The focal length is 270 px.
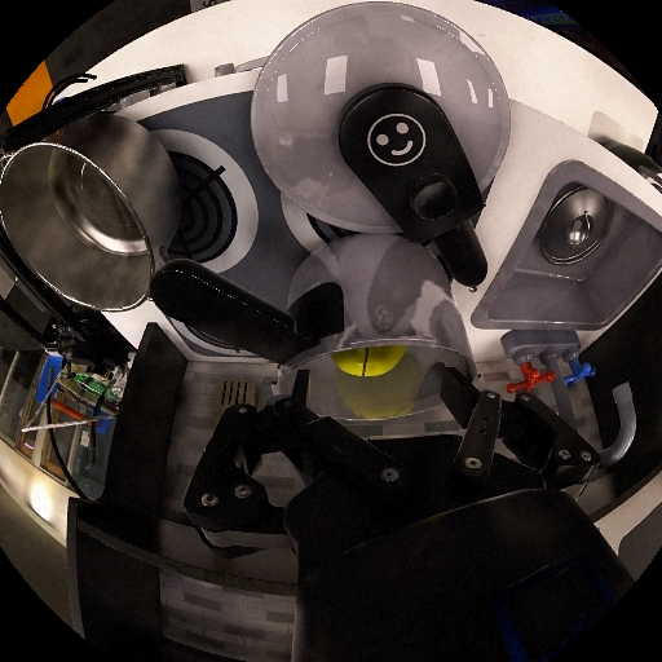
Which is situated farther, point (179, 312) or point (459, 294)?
point (459, 294)

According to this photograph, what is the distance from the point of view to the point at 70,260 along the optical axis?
127 mm

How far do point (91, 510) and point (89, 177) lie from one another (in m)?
0.239

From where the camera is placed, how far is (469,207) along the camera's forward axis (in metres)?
0.123

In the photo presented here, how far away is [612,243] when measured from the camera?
0.204m

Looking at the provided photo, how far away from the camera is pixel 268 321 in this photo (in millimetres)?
107

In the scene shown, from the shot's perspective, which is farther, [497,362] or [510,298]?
[497,362]

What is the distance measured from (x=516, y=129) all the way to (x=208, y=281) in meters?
0.169

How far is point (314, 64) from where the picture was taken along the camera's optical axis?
0.071m

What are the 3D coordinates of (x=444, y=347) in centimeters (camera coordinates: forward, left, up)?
(11.2, -5.0, -0.7)

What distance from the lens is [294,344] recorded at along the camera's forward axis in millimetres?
120

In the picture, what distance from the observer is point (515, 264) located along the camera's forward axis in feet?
0.569

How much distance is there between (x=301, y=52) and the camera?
6.8 cm

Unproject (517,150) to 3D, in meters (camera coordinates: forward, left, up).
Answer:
(0.103, -0.105, 0.101)

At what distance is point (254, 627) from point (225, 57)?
2.969 ft

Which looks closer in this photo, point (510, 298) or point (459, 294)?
point (459, 294)

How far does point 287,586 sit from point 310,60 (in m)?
0.249
